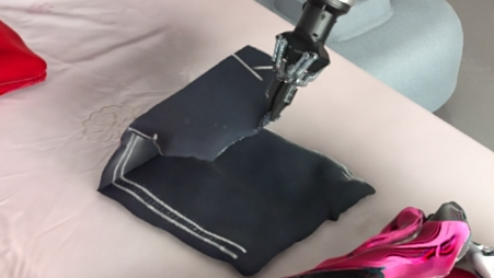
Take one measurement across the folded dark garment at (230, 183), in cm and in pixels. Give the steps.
Actual size ~ 28.7 cm
Edges: (165, 99), (283, 251)
Size in the image = sqrt((283 - 165)**2 + (251 - 99)**2) = 192 px
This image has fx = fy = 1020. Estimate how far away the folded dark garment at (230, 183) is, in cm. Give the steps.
Distance from the camera = focal length * actual size / size in the image = 1020 * 28.7 / 192 = 152.5 cm
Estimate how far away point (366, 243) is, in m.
1.324
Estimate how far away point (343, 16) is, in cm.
234.3
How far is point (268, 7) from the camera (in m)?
2.487
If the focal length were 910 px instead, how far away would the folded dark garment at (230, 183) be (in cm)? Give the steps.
Distance from the camera = focal length * actual size / size in the image = 910 * 28.7 / 192 = 136.0 cm
